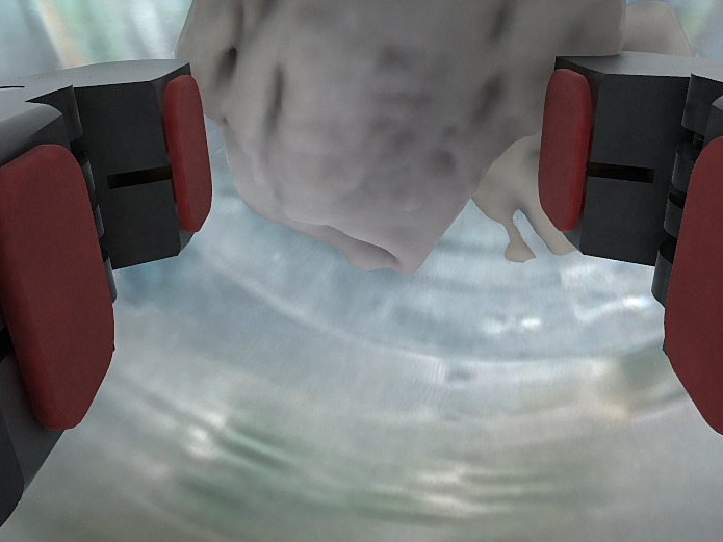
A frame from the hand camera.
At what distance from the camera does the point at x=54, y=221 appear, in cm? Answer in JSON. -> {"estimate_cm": 7.8}
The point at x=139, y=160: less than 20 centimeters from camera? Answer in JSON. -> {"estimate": true}
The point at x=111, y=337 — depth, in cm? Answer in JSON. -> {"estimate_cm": 9.7}
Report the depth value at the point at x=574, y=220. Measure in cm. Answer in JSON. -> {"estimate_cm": 13.5}
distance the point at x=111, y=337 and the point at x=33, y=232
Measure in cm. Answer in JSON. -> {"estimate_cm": 2.9}
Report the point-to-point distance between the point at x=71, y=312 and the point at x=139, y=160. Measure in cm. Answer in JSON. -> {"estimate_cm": 5.6}
